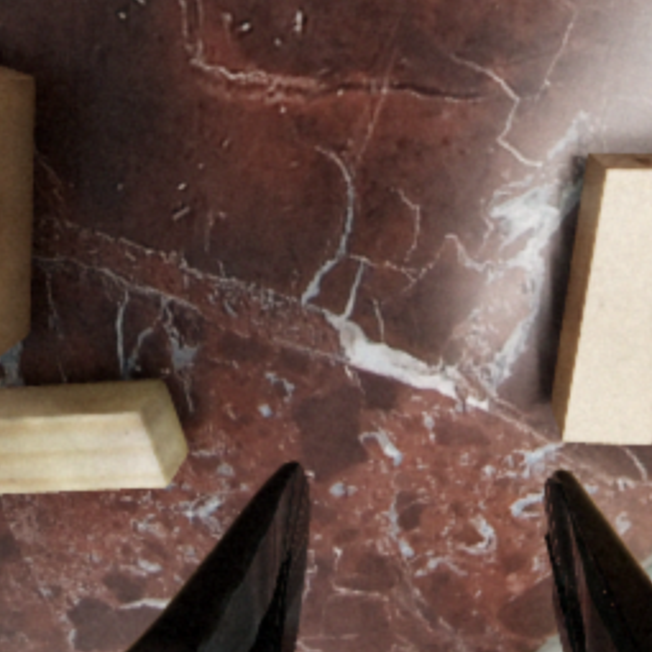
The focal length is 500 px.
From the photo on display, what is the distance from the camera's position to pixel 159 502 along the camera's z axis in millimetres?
197

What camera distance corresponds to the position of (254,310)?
0.478ft

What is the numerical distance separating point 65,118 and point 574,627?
0.478 ft

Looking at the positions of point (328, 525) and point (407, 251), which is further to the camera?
point (328, 525)

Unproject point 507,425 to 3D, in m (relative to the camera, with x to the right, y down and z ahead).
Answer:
(0.056, 0.028, 0.151)

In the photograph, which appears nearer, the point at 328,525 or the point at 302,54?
the point at 302,54

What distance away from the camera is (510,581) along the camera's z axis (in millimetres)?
189

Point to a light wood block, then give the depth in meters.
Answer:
(77, 428), 0.160 meters

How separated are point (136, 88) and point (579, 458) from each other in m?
0.159

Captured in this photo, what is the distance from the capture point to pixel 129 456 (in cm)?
16.3

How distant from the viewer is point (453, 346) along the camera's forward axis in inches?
5.49

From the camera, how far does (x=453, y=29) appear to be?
95mm

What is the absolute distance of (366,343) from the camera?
0.145 m

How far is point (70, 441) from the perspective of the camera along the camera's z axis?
16.4cm

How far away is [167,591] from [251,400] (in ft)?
0.333

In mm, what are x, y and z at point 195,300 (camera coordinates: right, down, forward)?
(-33, -10, 148)

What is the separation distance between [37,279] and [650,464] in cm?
18.6
